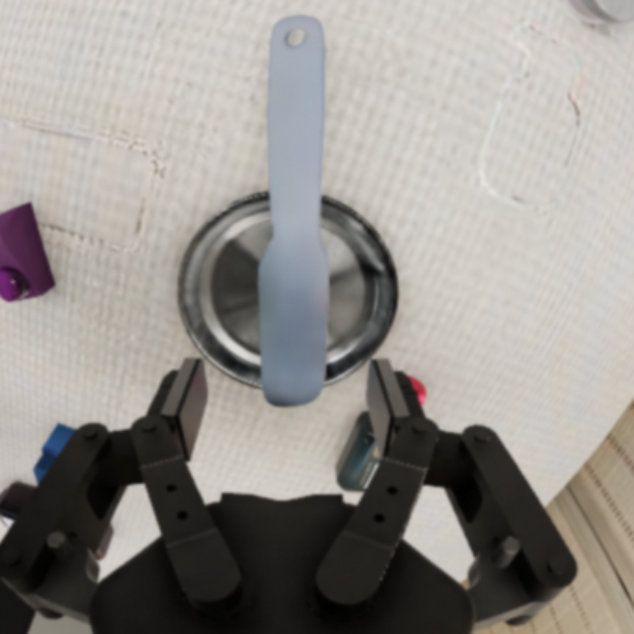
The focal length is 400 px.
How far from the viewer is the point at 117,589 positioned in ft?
0.211

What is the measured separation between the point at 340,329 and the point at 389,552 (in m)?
0.208

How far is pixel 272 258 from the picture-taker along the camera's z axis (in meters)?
0.201

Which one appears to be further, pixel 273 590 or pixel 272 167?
pixel 272 167

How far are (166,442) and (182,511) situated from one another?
0.030 meters

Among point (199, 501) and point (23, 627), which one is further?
point (23, 627)

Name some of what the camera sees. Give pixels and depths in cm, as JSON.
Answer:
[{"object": "blue-grey utensil", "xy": [290, 367], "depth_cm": 23.2}, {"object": "purple block", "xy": [23, 243], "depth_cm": 21.3}]

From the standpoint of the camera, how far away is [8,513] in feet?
1.030

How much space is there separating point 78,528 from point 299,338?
0.156 metres

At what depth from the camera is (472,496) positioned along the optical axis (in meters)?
0.113

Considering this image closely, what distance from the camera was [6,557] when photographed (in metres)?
0.060

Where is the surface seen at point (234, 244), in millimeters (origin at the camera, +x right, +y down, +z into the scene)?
(-52, -45, 244)

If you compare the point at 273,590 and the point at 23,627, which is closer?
the point at 273,590

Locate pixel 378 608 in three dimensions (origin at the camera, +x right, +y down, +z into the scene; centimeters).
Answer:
(1.3, 6.0, 6.6)

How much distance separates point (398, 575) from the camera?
0.074 metres

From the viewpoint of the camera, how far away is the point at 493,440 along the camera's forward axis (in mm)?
109

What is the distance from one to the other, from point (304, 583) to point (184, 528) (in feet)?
0.093

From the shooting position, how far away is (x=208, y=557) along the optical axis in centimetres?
6.8
